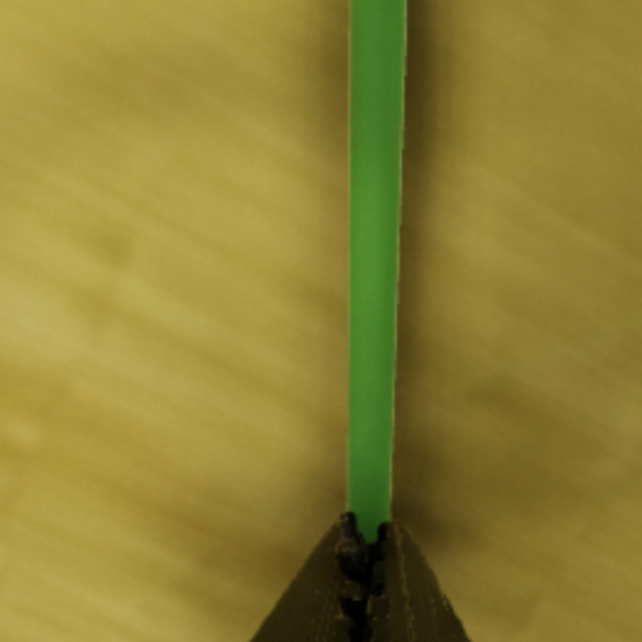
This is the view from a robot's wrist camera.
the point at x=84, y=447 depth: 0.10 m
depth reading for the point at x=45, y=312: 0.09 m
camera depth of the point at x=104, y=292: 0.09 m
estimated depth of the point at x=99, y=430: 0.10 m
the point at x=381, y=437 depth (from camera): 0.08 m
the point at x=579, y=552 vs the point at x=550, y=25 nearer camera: the point at x=550, y=25
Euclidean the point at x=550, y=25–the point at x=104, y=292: 0.05 m
